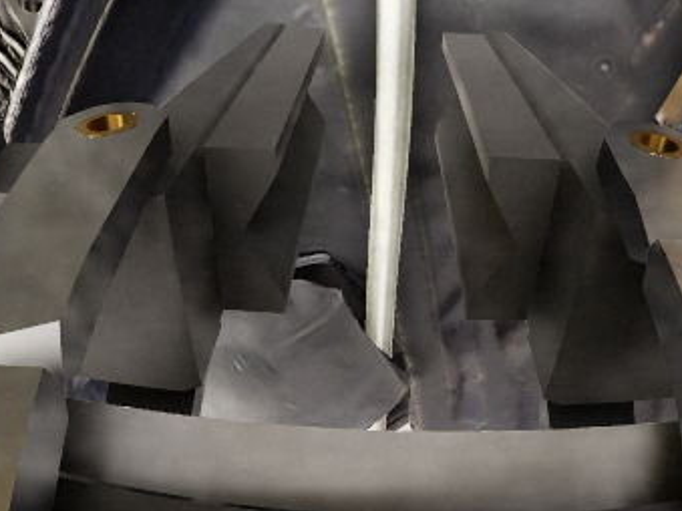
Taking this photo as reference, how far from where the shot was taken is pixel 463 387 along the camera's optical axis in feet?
0.62

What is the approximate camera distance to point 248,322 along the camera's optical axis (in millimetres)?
162

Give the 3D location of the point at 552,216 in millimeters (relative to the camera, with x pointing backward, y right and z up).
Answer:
(-59, 22, 4)

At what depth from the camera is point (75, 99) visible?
5.54 inches

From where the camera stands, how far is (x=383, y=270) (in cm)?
15.0

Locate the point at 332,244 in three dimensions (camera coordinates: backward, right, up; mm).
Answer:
(-161, -2, 3)

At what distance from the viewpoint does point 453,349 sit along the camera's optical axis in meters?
0.18

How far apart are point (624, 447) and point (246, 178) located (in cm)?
4.5

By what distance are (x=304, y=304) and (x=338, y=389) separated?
1.10 inches

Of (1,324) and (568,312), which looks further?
(568,312)

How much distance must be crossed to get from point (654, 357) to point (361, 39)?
9.9 centimetres

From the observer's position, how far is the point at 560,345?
0.06 metres

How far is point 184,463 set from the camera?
2.7 centimetres

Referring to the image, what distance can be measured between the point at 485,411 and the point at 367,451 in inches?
7.11

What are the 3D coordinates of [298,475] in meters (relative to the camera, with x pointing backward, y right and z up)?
(-0.027, -0.002, -0.011)

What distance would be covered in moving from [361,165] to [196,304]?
94 millimetres

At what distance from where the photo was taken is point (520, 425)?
200 mm

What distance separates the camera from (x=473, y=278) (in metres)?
0.07
